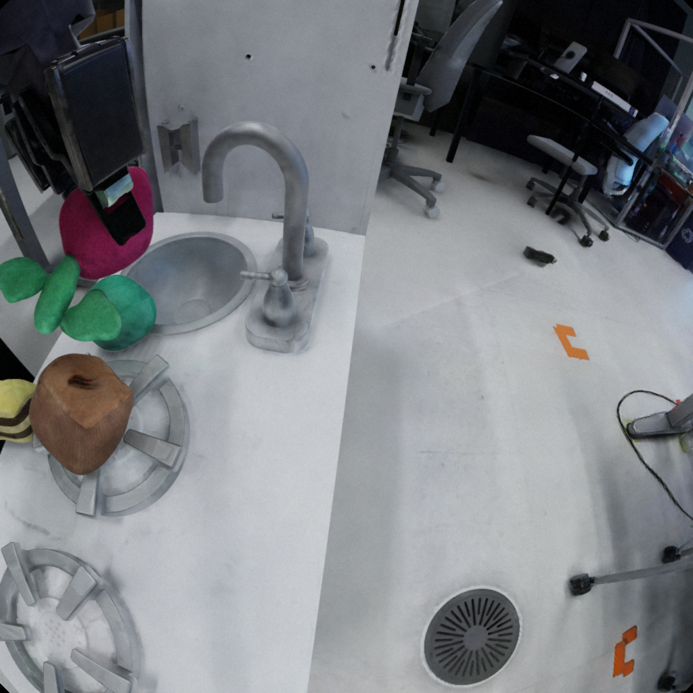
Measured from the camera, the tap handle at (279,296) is 26 cm away.
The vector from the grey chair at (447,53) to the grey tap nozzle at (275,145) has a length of 131 cm.
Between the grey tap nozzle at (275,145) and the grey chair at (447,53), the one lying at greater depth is the grey chair.
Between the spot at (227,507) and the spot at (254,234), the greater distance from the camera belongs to the spot at (254,234).
